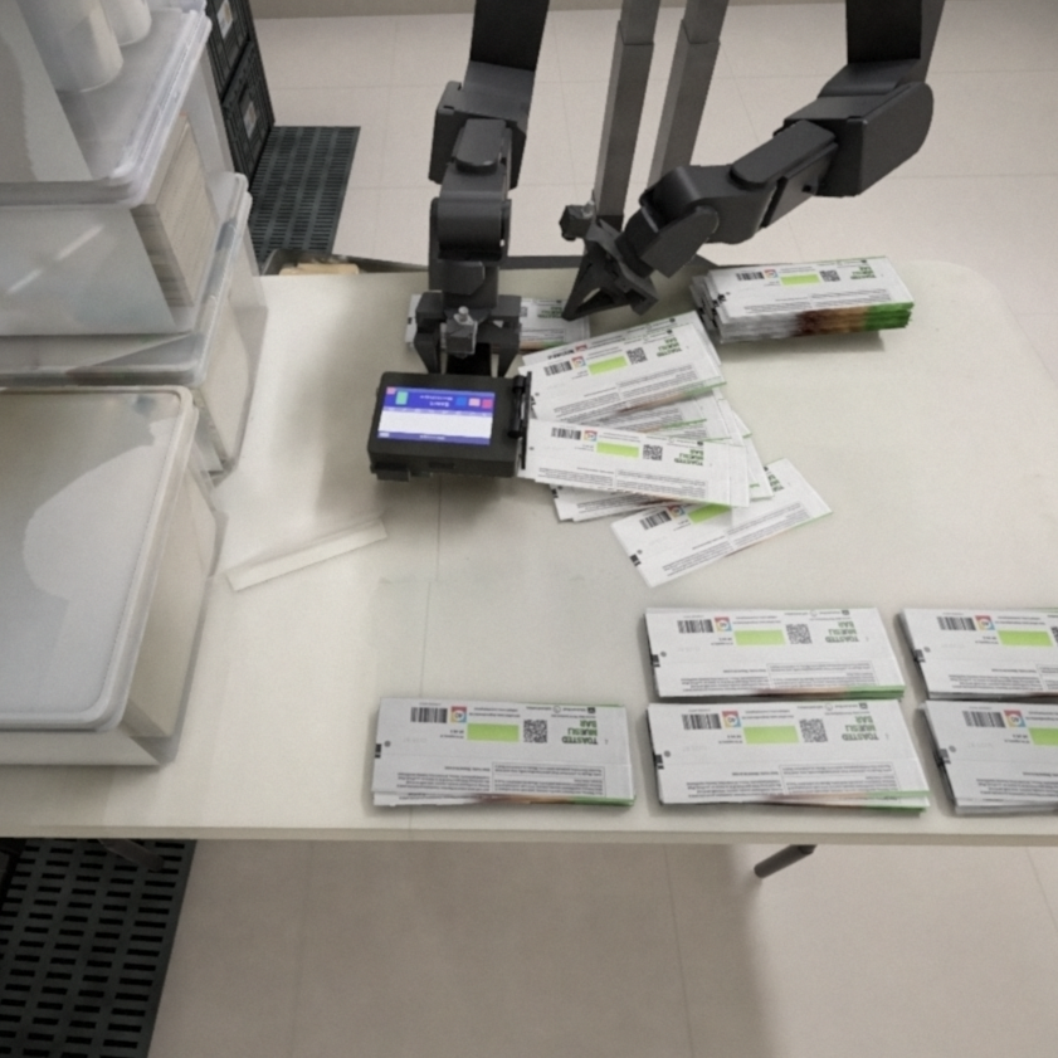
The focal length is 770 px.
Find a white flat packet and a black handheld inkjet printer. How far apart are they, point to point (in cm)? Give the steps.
White flat packet: at (1015, 644), depth ≈ 67.9 cm
Black handheld inkjet printer: at (451, 435), depth ≈ 73.4 cm
Gap across the image ≈ 52.9 cm
Depth gap = 73.4 − 67.9 = 5.5 cm
Total distance = √(gap across the image² + depth gap²) = √(52.9² + 5.5²) = 53.2 cm
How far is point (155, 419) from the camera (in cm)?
65.1
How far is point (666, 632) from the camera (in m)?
0.697
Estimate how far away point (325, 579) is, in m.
0.754
